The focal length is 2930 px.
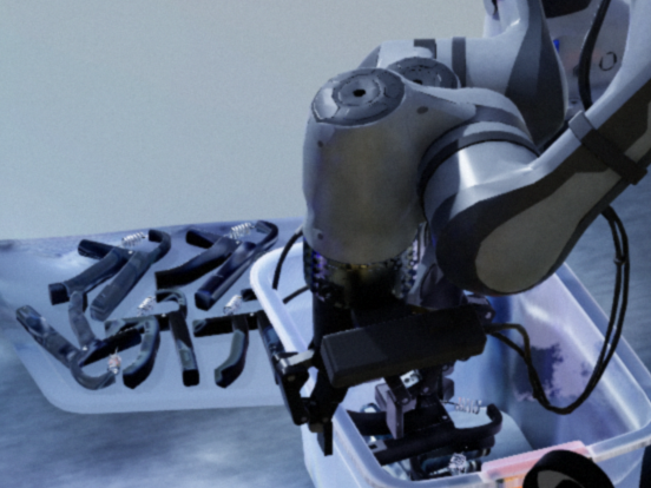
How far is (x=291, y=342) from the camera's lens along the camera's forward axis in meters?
2.529

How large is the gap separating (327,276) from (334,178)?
0.096 metres

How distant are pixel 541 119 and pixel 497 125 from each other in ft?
1.089

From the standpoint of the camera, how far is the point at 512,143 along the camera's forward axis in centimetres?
216.4

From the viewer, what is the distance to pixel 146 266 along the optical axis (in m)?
2.992

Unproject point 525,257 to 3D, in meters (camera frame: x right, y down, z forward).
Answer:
(0.145, 0.010, 2.121)

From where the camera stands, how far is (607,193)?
2125 mm

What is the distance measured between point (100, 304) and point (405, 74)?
0.595 meters

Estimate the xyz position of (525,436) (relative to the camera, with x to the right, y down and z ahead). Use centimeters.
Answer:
(18.7, 18.1, 274.1)

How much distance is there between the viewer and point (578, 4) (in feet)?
10.404

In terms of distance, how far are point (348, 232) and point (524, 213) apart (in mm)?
152

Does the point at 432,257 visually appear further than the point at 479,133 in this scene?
Yes

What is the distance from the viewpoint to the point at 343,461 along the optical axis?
97.68 inches

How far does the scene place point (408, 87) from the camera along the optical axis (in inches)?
85.15

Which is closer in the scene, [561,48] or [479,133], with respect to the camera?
[479,133]

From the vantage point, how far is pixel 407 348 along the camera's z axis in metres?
2.205

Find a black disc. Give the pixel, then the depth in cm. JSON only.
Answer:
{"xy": [571, 483], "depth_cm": 225.1}

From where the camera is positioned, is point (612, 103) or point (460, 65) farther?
point (460, 65)
